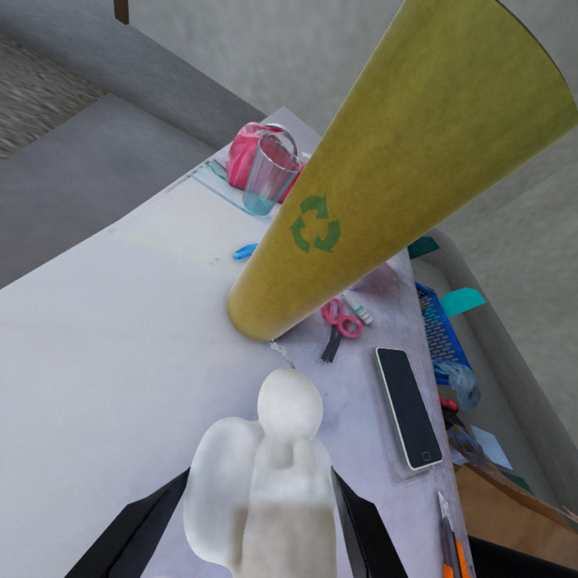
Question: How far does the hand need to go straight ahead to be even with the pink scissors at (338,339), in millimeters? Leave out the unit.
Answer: 193

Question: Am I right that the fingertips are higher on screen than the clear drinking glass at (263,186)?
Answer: no

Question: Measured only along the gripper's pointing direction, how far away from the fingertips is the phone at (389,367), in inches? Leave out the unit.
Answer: 8

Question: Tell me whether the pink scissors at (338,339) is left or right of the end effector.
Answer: right

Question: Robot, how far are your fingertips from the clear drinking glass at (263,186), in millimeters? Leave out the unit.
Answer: 333

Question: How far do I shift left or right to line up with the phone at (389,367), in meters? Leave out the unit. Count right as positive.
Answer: +0.18

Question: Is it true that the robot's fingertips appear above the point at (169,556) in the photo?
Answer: yes

